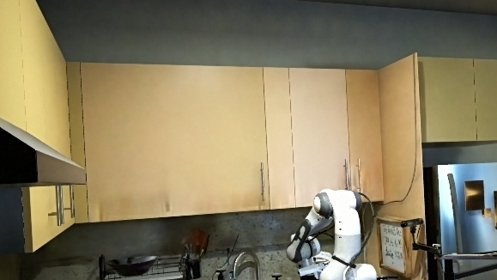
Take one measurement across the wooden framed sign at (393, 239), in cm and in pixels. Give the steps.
Real span: about 31.8 cm
Edges: (392, 216), (396, 273)
Span in pixels = sqrt((396 - 392)^2 + (273 - 216)^2) = 57 px
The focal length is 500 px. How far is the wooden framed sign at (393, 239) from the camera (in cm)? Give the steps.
Depth = focal length * real span / span in pixels = 500 * 31.8 / 57 = 278.9 cm
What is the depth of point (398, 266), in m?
2.74
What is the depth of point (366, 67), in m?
3.19
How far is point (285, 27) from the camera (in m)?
3.01
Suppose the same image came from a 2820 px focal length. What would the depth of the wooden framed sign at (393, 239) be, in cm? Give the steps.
Depth = focal length * real span / span in pixels = 2820 * 31.8 / 57 = 1573.3 cm
